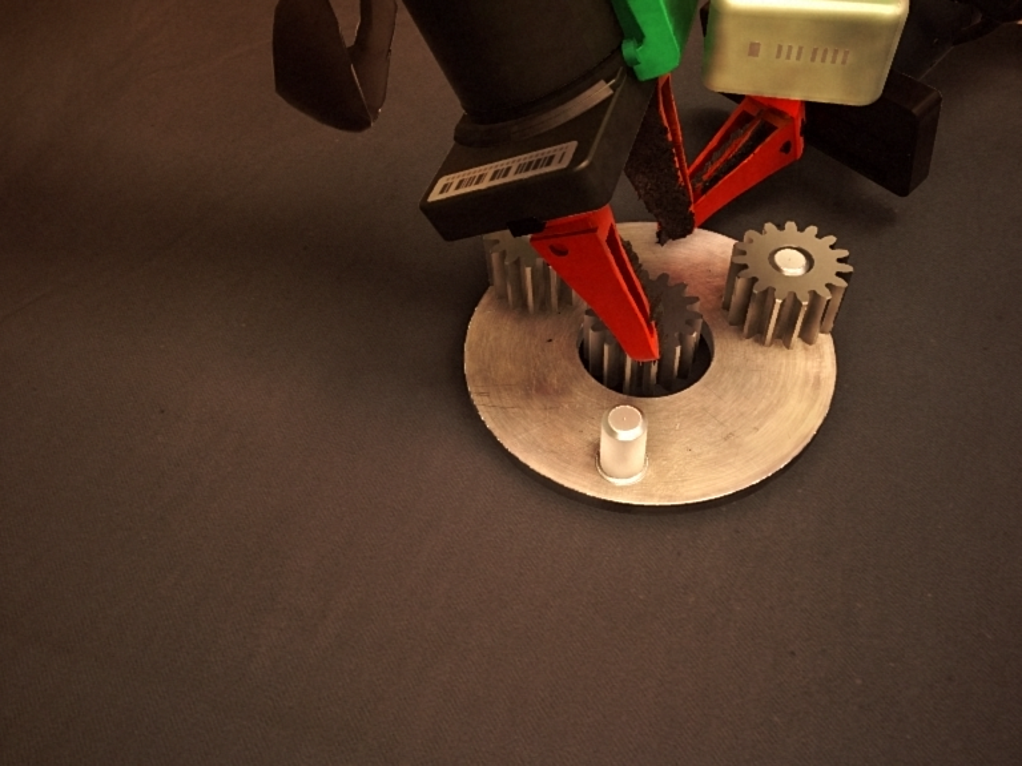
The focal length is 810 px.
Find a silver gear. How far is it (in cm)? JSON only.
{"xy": [828, 275], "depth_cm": 28.4}
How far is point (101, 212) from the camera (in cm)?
39.1
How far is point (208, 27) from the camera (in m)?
0.495
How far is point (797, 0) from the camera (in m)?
0.174
